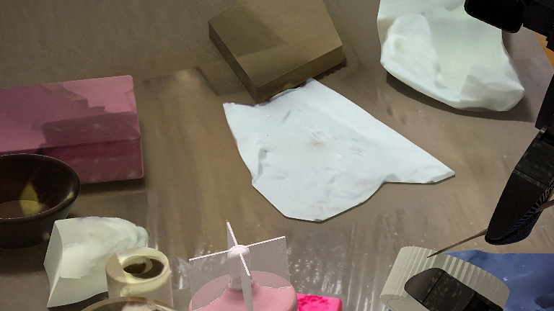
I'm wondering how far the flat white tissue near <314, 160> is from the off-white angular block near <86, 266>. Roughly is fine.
About 1 ft, straight-line.

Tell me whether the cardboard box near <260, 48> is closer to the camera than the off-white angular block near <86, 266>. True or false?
False

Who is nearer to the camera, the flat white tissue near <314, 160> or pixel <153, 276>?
Pixel <153, 276>, it seems.

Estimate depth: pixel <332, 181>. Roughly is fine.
6 ft from the camera.

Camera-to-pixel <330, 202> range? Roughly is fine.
6 ft or so.

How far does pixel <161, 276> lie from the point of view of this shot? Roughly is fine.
About 6 ft.

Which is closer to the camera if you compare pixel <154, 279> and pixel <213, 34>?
Pixel <154, 279>.

